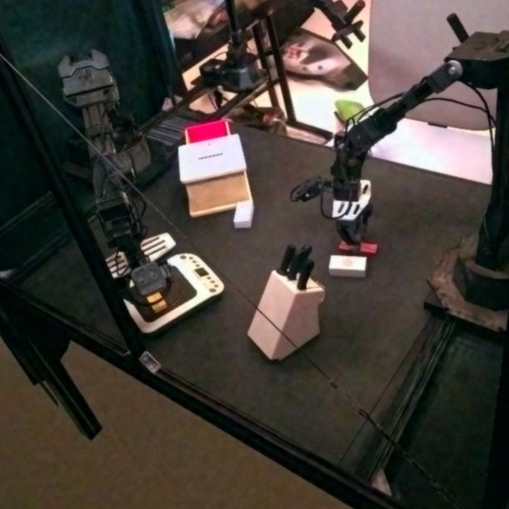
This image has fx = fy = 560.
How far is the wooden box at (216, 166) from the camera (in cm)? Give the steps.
Actual size ≈ 15.1 cm
Edges: (180, 175), (245, 160)
Size in pixels = √((245 - 180)² + (175 - 160)²) = 67 px
Distance = focal length · actual size / size in pixels = 560 · 15.1 / 67 = 126.2 cm
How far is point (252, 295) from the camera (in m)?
1.098
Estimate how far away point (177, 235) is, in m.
1.274
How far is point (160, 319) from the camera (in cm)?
104.1
